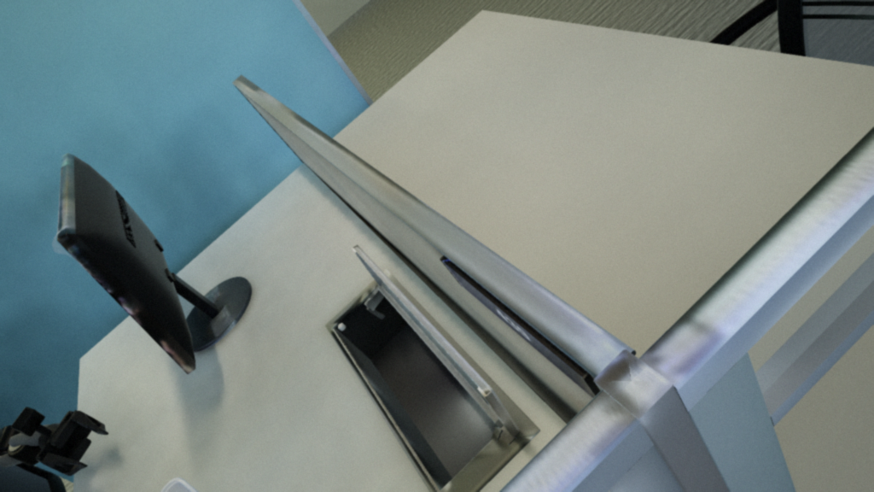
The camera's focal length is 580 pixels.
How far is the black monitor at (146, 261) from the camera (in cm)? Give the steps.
Actual size ≈ 44.3 cm
Endpoints: (59, 182), (226, 334)
Apparent size = √((226 - 59)² + (334 - 182)²) = 226 px
Distance = focal length × actual size / apparent size = 580 × 44.3 / 226 = 113.7 cm
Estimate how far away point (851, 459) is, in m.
0.608
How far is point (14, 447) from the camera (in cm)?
116.4
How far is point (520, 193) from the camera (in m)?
1.071
